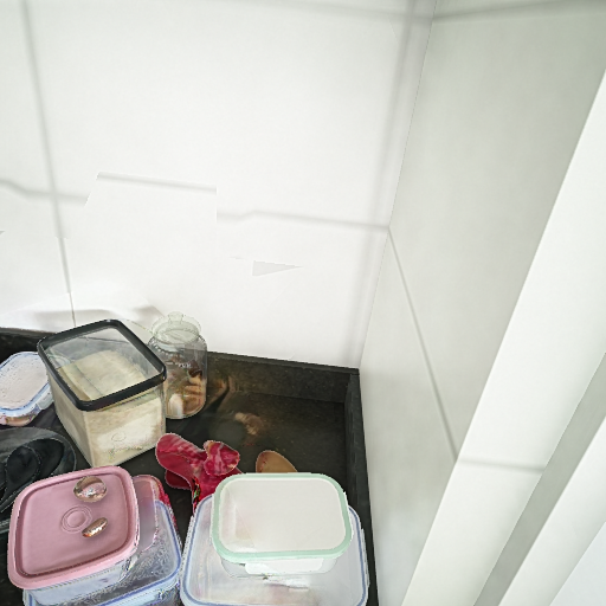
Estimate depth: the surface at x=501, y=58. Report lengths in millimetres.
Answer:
406
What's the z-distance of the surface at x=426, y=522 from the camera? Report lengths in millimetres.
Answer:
457
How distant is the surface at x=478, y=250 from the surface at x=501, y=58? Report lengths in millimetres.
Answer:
164
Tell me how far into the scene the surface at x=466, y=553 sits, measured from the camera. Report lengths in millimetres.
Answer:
459
